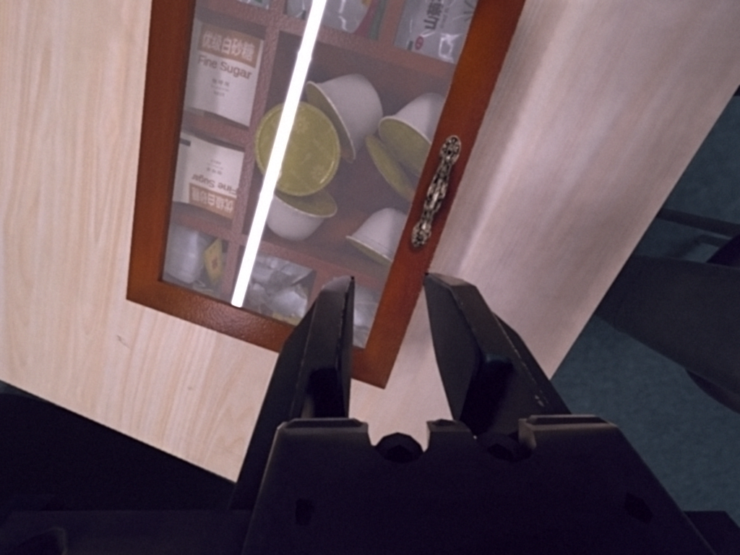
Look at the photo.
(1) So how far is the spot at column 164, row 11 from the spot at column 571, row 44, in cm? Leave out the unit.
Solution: 24.8
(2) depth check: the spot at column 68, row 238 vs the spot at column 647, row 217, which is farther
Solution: spot at column 68, row 238
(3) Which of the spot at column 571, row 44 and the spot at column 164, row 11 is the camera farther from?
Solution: spot at column 571, row 44
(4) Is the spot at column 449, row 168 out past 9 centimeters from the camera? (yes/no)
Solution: yes
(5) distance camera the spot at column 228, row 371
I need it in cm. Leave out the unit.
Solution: 27.3
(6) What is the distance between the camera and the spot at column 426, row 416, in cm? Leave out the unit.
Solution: 25.9
